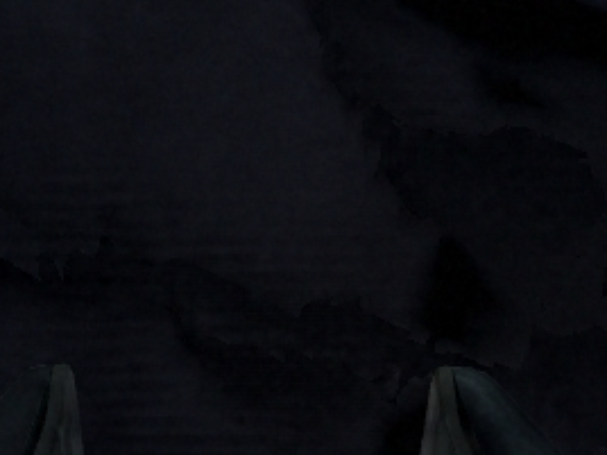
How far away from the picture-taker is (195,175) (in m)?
0.128

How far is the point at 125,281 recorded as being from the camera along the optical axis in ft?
0.406

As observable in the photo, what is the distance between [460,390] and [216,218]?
51mm

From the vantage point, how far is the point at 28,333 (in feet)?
0.403

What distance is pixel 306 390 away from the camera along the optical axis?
12.3cm

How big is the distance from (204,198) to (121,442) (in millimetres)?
28

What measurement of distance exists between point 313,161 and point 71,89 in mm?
28

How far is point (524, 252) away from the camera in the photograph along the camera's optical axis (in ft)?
0.415

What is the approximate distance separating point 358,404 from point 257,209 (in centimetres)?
2.4

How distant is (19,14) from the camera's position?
0.420 feet

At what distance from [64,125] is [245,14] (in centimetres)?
2.4

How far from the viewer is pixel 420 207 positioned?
0.127 m

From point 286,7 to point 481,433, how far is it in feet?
0.226

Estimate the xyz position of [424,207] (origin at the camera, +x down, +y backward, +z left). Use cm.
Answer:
(-0.2, -12.7, -1.3)

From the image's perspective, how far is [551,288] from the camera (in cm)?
12.6

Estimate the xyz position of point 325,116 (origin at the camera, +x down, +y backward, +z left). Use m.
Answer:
(-0.012, -0.130, -0.002)

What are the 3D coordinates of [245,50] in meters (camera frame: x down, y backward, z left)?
(-0.020, -0.131, 0.006)

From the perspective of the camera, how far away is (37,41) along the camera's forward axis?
0.128 meters
